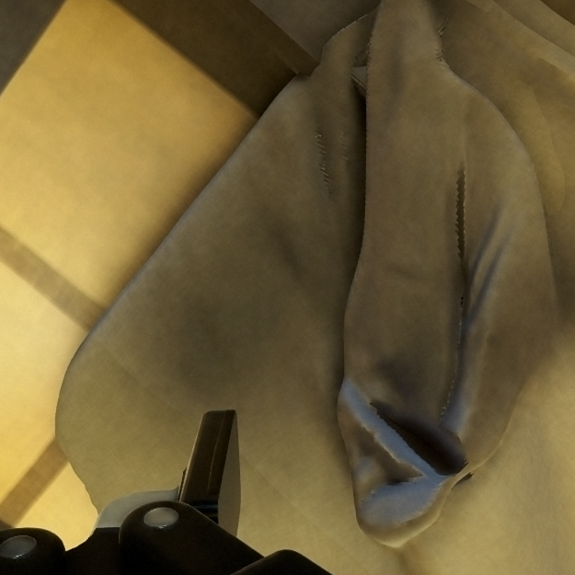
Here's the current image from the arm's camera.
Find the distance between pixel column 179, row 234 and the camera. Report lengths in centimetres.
21.7 cm
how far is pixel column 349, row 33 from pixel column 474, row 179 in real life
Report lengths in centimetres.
5.3 cm
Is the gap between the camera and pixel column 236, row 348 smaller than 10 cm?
Nope
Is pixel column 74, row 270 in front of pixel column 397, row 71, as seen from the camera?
Nope
